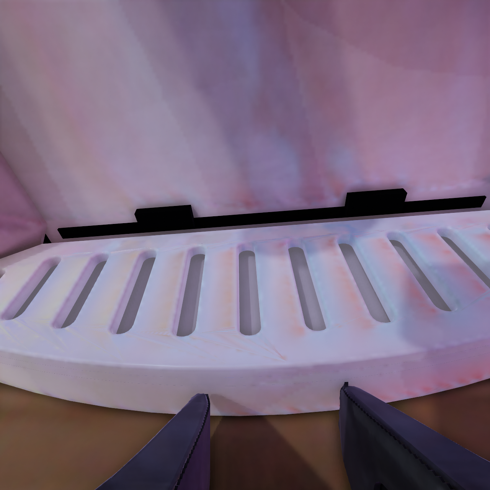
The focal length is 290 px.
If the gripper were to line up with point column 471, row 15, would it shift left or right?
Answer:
right
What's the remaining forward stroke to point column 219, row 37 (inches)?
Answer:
about 1.0 inches
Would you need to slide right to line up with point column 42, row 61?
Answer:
no
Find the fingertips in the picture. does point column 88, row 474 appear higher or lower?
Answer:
lower
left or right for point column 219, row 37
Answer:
left
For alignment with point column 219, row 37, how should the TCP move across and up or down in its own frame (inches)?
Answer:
0.6 inches left; 3.7 inches up
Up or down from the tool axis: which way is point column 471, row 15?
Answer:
up
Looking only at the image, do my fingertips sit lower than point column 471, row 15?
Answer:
yes
